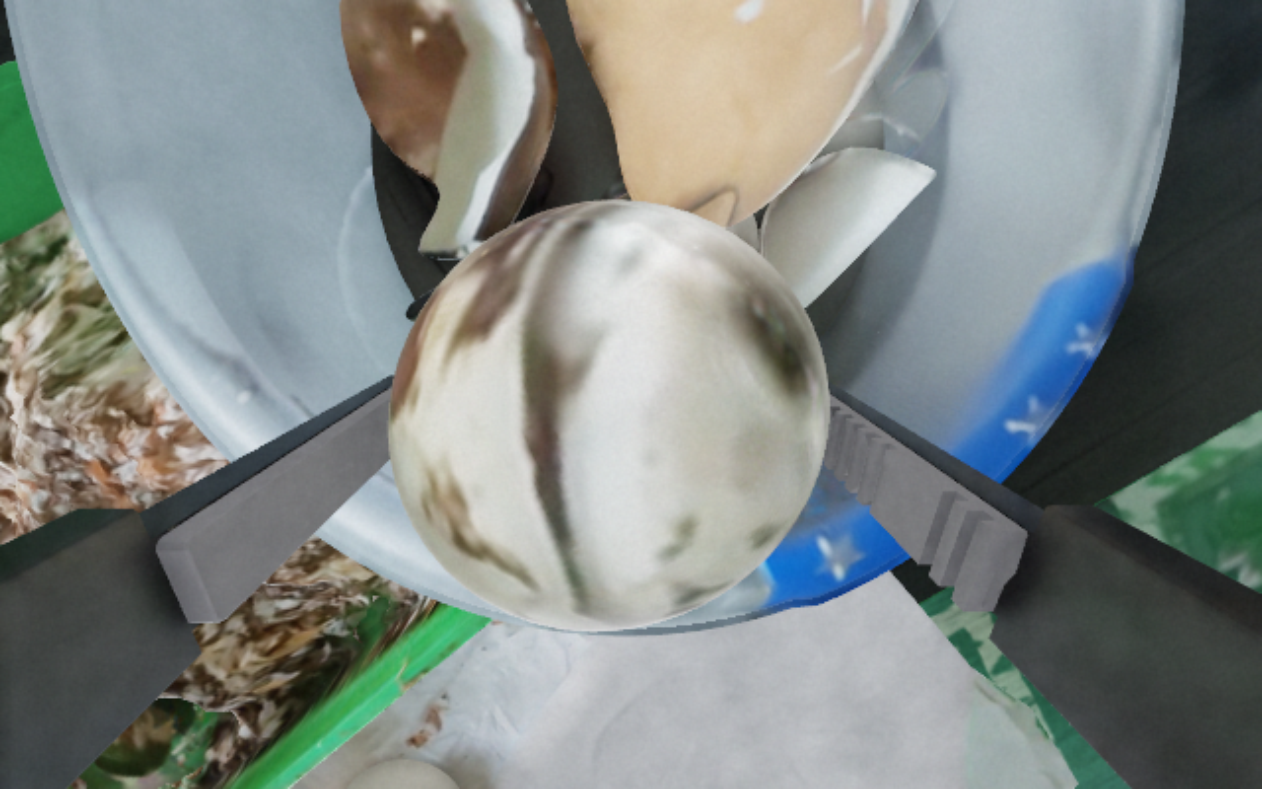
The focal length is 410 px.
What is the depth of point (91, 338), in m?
0.23
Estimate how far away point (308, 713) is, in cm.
27.8
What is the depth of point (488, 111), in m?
0.18
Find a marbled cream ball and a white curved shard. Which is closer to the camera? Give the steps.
Marbled cream ball: pixel (584, 413), depth ≈ 5.1 cm
White curved shard: pixel (835, 225), depth ≈ 19.6 cm
Comparison: 5.1 < 19.6
Closer: marbled cream ball
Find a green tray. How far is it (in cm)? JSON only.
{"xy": [318, 738], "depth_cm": 25.0}
